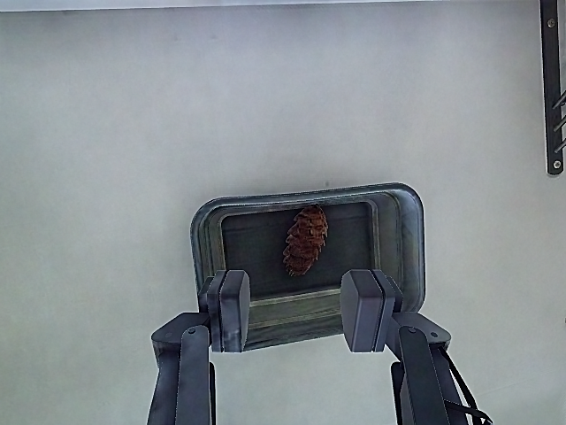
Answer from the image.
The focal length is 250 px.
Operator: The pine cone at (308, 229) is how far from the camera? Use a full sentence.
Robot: The pine cone at (308, 229) is at a depth of 8.1 in.
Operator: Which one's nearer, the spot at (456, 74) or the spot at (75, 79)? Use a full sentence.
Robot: Comparing the spot at (456, 74) and the spot at (75, 79), the smaller distance from the camera belongs to the spot at (75, 79).
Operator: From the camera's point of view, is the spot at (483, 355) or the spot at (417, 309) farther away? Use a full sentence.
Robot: Between the spot at (417, 309) and the spot at (483, 355), the more distant from the lens is the spot at (483, 355).
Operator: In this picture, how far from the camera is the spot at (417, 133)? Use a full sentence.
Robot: The camera is separated from the spot at (417, 133) by 9.9 in.
